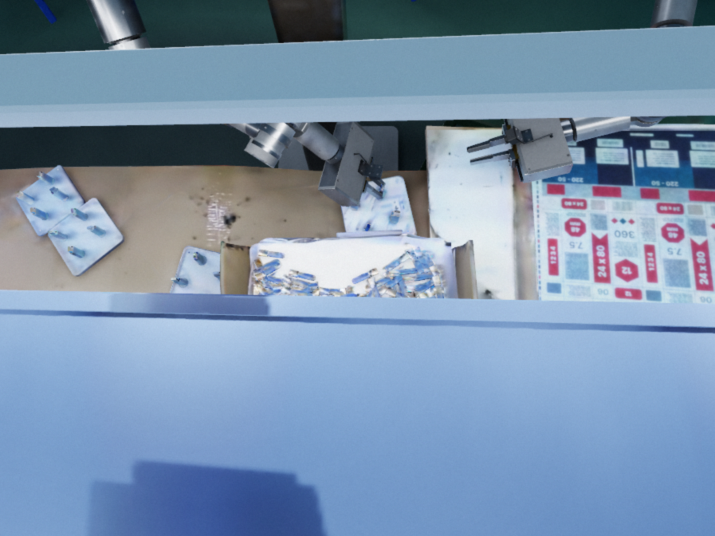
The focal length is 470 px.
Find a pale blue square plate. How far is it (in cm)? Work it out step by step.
Pixel: (74, 238)
Endpoints: (59, 254), (111, 217)
Apparent size = √((111 − 59)² + (254 − 217)²) = 64 px
True size ≈ 14.9 cm
Depth = focal length × true size ÷ apparent size = 470 × 14.9 ÷ 64 = 109.4 cm
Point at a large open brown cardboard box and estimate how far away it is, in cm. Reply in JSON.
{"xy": [240, 266], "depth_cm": 87.2}
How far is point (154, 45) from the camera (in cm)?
221.4
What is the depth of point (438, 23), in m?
2.054
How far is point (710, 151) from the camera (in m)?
0.974
